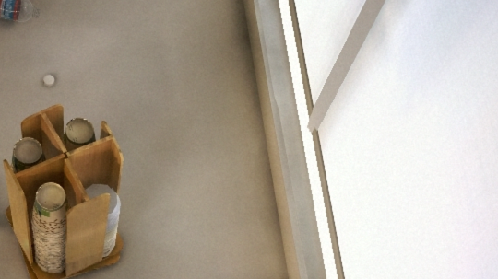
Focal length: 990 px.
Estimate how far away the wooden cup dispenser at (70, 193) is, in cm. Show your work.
Physical span ≈ 24.1 cm
Edges: (8, 197), (118, 191)
Span in the image = √((118 − 8)² + (197 − 191)²) = 110 px
Depth = focal length × physical span / span in the image = 990 × 24.1 / 110 = 216.9 cm
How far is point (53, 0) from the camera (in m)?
2.646
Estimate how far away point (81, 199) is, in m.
1.986
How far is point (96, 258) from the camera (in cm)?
232.5
